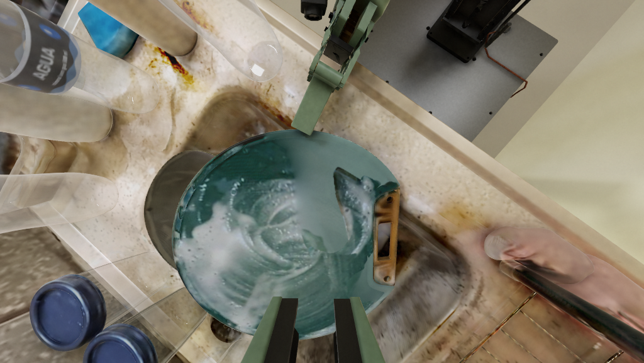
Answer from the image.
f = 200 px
### Checking: how far is the surface at (x=471, y=213) from my camera right now? Roughly is fine.
Estimated at 0.26 meters.

### Which one is less deep in the scene, the metal dish rack at (x=598, y=322) or the clear water bottle at (x=117, y=80)?
Pretty sure it's the metal dish rack.

### Report the depth difference of the surface at (x=226, y=345) with respect to the surface at (x=480, y=240). Roughly is fine.
The surface at (x=226, y=345) is 0.06 meters farther back.

### Estimate the distance between the camera and the clear jar at (x=119, y=286). Roughly is fine.
The camera is 0.26 meters from the clear jar at (x=119, y=286).

### How much distance lies between the clear jar at (x=119, y=286) and the metal dish rack at (x=598, y=322), point to point? Roughly is fine.
About 0.48 meters apart.

